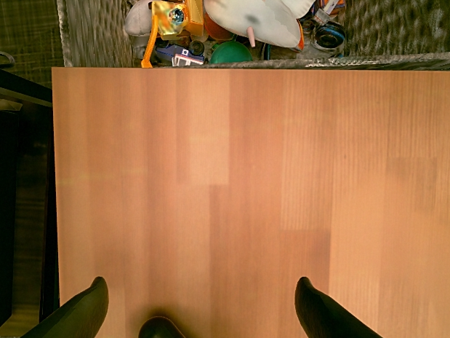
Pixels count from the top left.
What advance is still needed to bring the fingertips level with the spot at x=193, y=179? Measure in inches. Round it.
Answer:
5 in ahead.
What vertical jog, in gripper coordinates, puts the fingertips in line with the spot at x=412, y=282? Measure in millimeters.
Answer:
You'd move 63 mm down.
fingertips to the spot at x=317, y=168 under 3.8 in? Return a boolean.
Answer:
False
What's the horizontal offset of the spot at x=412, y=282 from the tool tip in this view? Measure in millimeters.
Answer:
189 mm to the right.
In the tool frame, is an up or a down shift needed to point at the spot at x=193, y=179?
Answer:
Move the gripper up.
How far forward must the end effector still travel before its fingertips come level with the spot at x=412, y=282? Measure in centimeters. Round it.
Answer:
Around 12 cm forward.
